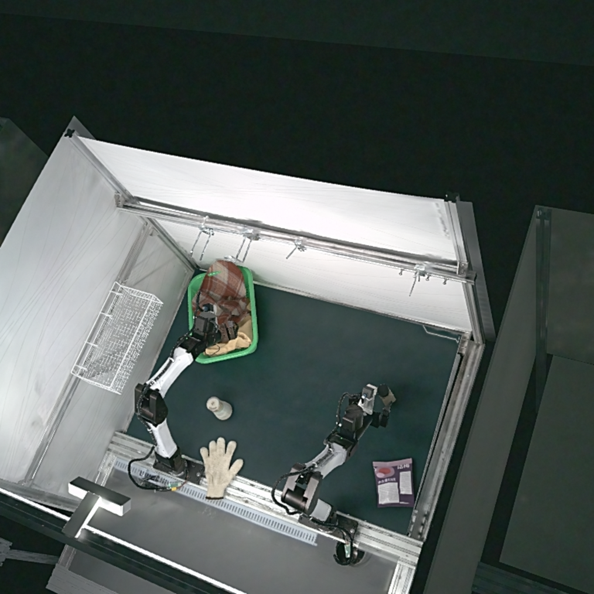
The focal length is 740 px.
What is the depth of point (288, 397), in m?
2.70
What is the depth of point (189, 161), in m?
2.10
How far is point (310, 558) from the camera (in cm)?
244.6
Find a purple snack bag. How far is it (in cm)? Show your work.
Pixel: (387, 491)
Edge pixels: (392, 461), (396, 506)
Apparent size = √((396 - 392)² + (506 - 461)²) = 45 px
Physical size ≈ 14.7 cm
Depth = focal length · physical size / apparent size = 740 · 14.7 / 45 = 241.7 cm
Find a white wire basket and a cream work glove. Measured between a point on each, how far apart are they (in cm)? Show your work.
White wire basket: at (92, 382), depth ≈ 254.7 cm
Cream work glove: at (213, 462), depth ≈ 266.8 cm
Offset in the image plane ≈ 50.9 cm
Depth offset = 266.8 - 254.7 = 12.1 cm
Total distance = √(offset in the image plane² + depth offset²) = √(50.9² + 12.1²) = 52.3 cm
